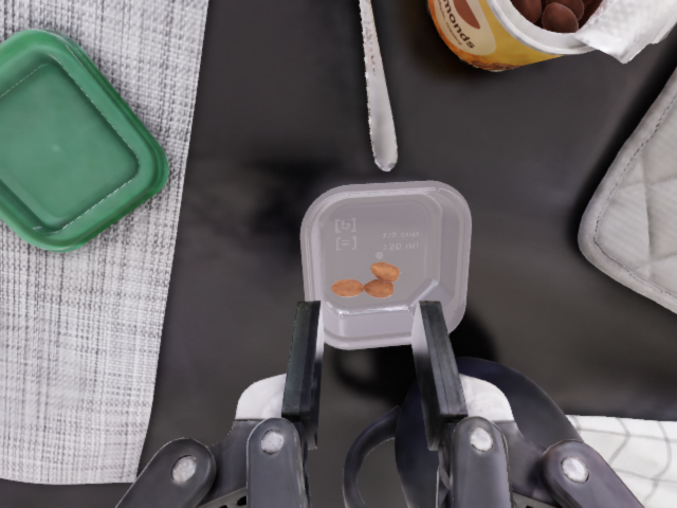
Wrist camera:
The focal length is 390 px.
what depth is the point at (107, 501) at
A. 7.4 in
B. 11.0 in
B
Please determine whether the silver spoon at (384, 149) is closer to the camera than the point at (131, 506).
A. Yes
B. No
B
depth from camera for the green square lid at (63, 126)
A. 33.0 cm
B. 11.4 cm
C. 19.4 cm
C
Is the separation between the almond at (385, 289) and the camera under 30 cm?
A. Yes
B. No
A
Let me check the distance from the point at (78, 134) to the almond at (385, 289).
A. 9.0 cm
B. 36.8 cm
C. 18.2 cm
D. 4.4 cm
C
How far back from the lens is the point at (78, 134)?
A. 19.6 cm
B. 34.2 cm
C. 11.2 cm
A
